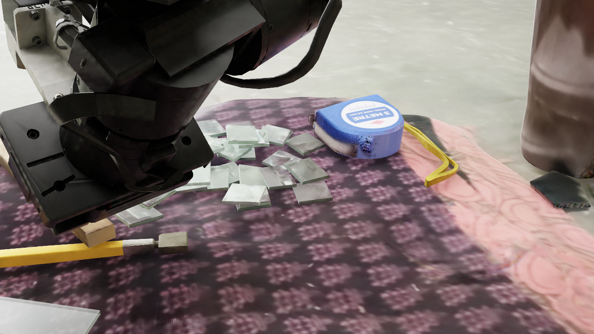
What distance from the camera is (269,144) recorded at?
0.502 meters

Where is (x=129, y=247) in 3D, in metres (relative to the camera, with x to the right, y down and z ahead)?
(-0.110, 0.053, 0.377)

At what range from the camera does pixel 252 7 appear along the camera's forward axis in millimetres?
255

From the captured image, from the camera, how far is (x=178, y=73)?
0.224 meters

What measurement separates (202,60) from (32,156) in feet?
0.385

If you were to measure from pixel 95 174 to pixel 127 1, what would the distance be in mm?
104

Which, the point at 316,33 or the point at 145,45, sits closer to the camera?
the point at 145,45

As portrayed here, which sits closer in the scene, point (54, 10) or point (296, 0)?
point (296, 0)

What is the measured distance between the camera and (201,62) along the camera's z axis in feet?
0.768

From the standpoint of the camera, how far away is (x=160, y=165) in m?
0.290

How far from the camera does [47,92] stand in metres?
0.302

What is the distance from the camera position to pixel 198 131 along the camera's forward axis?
34.3 centimetres

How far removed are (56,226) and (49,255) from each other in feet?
0.234

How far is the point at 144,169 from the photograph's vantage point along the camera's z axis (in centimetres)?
28.2

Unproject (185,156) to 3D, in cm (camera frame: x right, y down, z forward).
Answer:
(-6.5, -0.6, 33.2)

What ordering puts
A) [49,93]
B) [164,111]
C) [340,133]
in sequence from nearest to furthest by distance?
[164,111] < [49,93] < [340,133]

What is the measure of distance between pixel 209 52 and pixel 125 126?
0.051 metres
